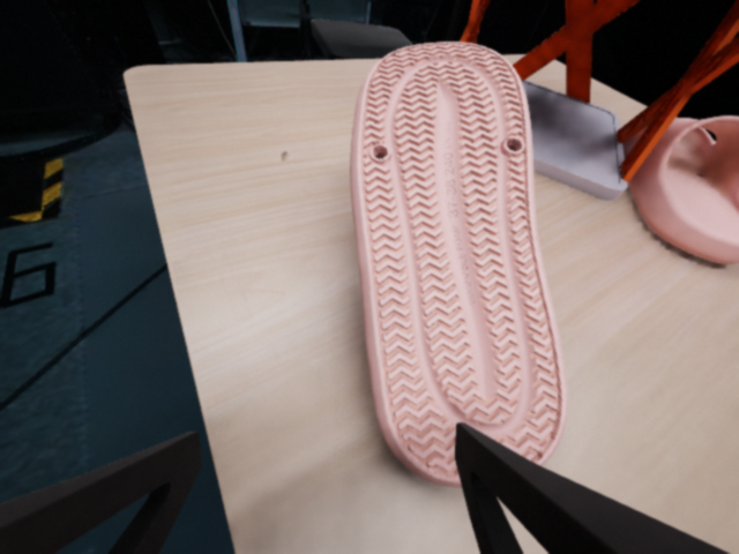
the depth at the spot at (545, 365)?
~4.7 in
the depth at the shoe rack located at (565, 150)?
~13.1 in
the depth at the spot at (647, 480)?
~5.8 in
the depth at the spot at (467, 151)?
~5.8 in
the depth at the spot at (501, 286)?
~5.1 in
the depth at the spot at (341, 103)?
~13.5 in
